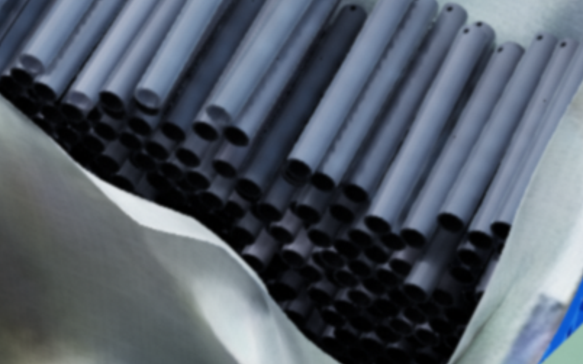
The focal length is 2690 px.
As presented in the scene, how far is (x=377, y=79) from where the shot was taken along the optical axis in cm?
143.2

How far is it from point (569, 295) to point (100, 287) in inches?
13.60

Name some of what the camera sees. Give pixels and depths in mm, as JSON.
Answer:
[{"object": "grey cylinder", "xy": [164, 63], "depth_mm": 1404}]

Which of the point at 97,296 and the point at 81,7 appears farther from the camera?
the point at 97,296

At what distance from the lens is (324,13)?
146.1 cm

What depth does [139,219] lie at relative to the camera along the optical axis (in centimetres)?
135.5

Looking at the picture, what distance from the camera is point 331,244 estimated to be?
56.82 inches

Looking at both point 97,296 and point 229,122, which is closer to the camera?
point 229,122

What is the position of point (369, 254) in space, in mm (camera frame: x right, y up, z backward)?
(41, -39, -1442)

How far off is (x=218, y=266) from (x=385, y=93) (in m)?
0.128

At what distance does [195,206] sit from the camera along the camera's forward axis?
1.499 metres

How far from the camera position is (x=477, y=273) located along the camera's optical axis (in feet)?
4.676

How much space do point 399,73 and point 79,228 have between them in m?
0.196

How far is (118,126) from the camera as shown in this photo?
1452mm

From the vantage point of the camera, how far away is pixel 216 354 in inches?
58.94

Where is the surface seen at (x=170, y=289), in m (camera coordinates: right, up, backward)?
(-0.066, -0.059, -1.476)

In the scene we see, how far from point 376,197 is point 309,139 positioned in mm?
46
